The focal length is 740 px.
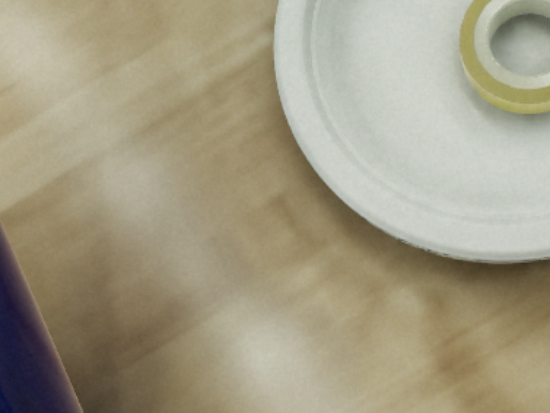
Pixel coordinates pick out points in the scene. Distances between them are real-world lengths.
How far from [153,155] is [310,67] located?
7.5 cm

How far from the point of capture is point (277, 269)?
10.60 inches

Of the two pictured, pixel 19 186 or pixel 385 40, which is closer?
pixel 385 40

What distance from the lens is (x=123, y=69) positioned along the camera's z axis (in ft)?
0.98

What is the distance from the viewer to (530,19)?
24.5cm

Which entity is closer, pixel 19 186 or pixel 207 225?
pixel 207 225

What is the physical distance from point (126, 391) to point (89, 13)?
151 mm

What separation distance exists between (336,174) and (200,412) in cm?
9.9

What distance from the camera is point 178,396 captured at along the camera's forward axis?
0.27 meters

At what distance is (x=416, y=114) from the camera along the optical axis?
25.2cm

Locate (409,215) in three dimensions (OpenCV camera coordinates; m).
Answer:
(0.043, 0.003, 0.233)

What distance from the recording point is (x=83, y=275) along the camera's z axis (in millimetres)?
290

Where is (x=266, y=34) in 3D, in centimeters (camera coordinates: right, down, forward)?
(-0.3, -6.7, 28.5)

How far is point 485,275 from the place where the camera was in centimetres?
24.9

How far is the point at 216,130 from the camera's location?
28.4cm

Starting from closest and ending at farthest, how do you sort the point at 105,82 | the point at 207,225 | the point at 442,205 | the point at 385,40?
1. the point at 442,205
2. the point at 385,40
3. the point at 207,225
4. the point at 105,82

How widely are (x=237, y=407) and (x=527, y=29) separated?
6.56 inches
